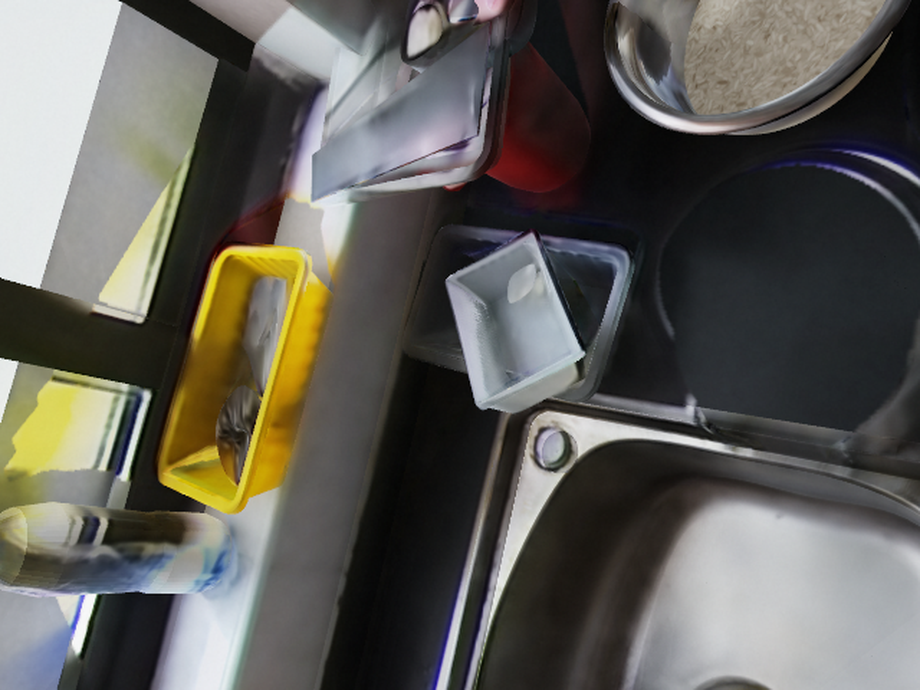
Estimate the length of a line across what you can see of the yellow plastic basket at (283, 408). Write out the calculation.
True size ≈ 21.8 cm
Opposite edges: (211, 506), (282, 246)
Apparent size = √((282 - 211)² + (506 - 246)²) = 270 px
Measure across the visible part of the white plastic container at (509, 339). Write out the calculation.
True size ≈ 9.6 cm
Opposite edges: (461, 346), (567, 303)
Apparent size = √((567 - 461)² + (346 - 303)²) = 114 px
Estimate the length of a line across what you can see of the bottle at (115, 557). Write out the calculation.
True size ≈ 6.5 cm
Opposite edges: (115, 508), (115, 593)
Apparent size = 593 - 508 = 85 px
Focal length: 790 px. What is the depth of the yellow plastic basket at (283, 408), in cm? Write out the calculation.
Depth = focal length · true size / apparent size = 790 · 21.8 / 270 = 63.8 cm
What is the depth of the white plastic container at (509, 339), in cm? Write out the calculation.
Depth = focal length · true size / apparent size = 790 · 9.6 / 114 = 66.5 cm
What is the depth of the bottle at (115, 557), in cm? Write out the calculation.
Depth = focal length · true size / apparent size = 790 · 6.5 / 85 = 60.4 cm
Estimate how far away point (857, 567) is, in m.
0.68
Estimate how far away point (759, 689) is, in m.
0.71
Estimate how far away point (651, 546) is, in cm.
78.1
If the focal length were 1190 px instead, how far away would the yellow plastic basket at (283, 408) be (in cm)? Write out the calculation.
Depth = focal length · true size / apparent size = 1190 · 21.8 / 270 = 96.1 cm
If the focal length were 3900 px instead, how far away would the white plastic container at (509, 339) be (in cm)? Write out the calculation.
Depth = focal length · true size / apparent size = 3900 · 9.6 / 114 = 328.4 cm
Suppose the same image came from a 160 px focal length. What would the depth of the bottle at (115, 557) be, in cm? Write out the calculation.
Depth = focal length · true size / apparent size = 160 · 6.5 / 85 = 12.2 cm
